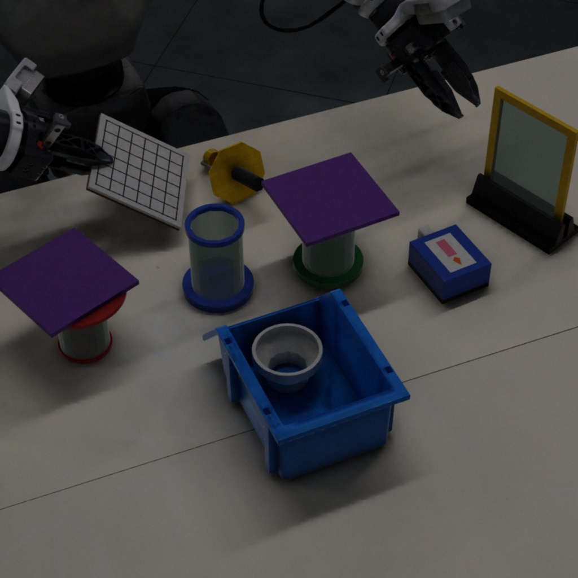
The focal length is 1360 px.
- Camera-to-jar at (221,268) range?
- 1.29m
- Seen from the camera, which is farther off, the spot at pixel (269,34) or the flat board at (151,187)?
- the spot at pixel (269,34)
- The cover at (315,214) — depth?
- 1.28m
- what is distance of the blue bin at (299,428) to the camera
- 1.12m
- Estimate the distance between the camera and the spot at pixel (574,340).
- 1.29m
